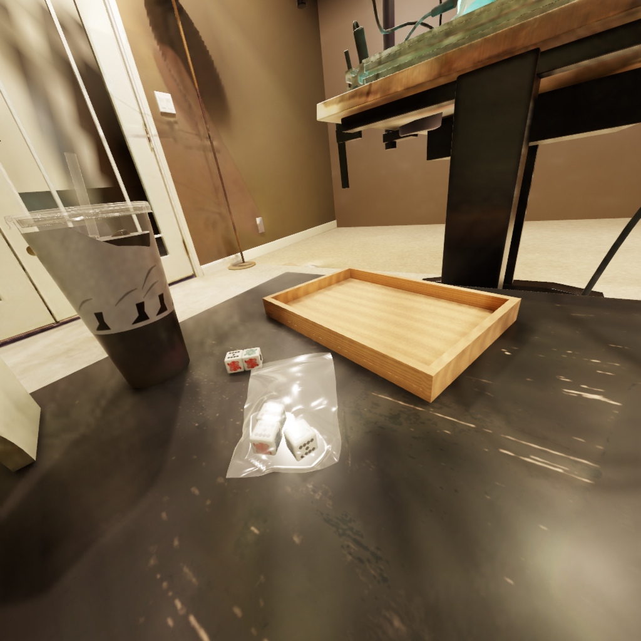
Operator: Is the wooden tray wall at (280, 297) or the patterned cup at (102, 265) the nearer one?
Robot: patterned cup
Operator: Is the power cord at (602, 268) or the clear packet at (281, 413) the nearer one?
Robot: clear packet
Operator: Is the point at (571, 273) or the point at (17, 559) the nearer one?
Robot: point at (17, 559)
